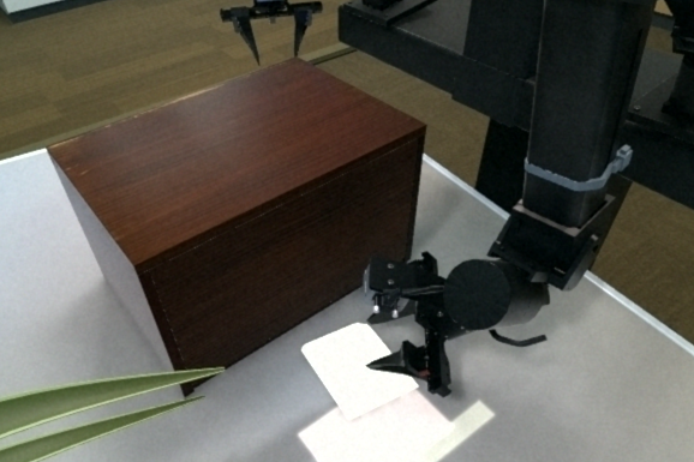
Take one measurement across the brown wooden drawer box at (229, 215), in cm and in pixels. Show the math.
True size ≈ 40.2 cm
Endpoints: (102, 273), (427, 126)
Size in the image = √((427 - 102)² + (273 - 126)²) = 357 px
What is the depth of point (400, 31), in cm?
88.2
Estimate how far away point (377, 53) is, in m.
0.949
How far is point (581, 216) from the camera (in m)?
0.419
